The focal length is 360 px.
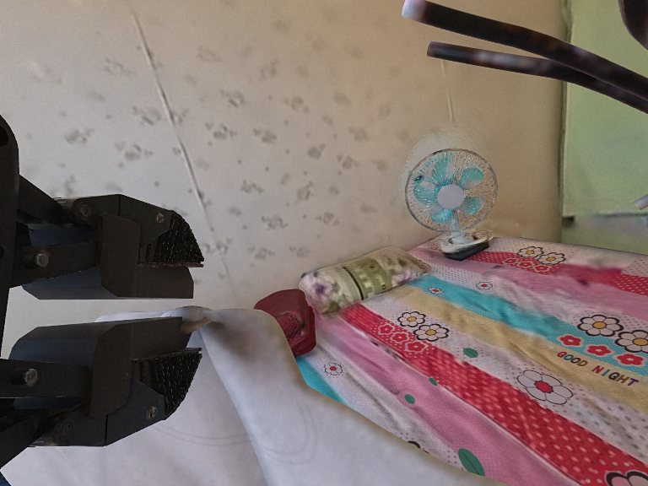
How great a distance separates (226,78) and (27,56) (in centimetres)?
55.1

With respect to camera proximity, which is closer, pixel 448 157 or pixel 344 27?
pixel 344 27

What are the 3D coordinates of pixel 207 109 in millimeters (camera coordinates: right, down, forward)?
(-399, -460, 1223)

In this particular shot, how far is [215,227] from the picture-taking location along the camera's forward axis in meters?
1.28

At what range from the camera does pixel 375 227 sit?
158.0 centimetres

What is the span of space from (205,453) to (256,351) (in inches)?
4.55

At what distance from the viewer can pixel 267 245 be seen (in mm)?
1372

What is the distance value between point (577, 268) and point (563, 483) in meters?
0.77

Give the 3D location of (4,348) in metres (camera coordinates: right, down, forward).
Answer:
(-0.948, 0.314, 1.056)

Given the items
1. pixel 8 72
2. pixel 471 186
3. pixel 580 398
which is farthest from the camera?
pixel 471 186

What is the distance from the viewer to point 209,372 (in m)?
0.20

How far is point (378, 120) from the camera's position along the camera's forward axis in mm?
1523

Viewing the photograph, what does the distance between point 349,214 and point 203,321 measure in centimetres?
136.2

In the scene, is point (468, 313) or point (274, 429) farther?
point (468, 313)

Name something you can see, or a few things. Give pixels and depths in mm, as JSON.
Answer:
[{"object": "green floral pillow", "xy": [333, 280], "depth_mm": 1363}, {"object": "black metal coat rack", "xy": [585, 65], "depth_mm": 306}]

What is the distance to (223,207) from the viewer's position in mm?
1283

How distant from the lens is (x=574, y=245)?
124.5cm

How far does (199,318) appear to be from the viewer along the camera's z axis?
0.568 ft
